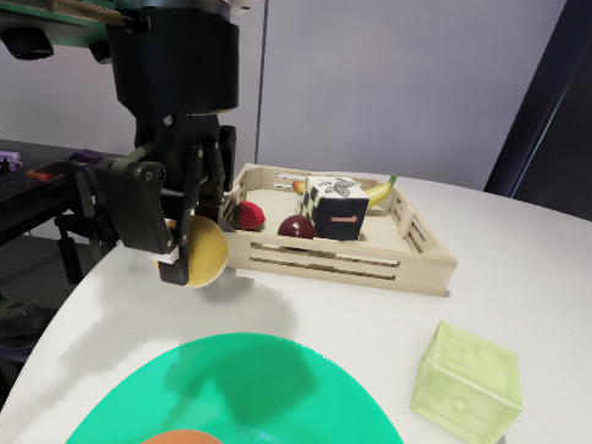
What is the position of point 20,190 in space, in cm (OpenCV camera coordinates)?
(-38.4, -4.4, 37.8)

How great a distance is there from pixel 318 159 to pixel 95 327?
112.1 centimetres

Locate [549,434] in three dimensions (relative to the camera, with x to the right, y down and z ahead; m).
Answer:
(0.193, 0.164, 0.243)

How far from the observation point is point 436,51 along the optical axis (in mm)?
1092

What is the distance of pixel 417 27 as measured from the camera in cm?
106.0

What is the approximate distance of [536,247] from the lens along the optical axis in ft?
1.770

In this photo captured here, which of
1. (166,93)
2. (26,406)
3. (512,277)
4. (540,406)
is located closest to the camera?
(166,93)

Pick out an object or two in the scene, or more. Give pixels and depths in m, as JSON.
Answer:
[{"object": "red toy strawberry", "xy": [241, 219], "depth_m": 0.428}, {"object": "yellow-green toy block", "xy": [482, 402], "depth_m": 0.211}, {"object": "yellow orange toy fruit", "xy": [202, 243], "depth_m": 0.217}]

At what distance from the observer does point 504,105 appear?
3.830ft

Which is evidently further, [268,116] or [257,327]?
[268,116]

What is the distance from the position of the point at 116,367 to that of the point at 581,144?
1.419 meters

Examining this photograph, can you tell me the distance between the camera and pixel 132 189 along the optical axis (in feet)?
0.462

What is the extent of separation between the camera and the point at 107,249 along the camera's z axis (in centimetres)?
50.0

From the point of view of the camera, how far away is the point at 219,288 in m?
0.331

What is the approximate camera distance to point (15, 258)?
1.370 meters

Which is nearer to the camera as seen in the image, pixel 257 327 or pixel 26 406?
pixel 26 406

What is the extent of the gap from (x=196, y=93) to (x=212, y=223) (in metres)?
0.108

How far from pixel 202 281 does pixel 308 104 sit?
109.4cm
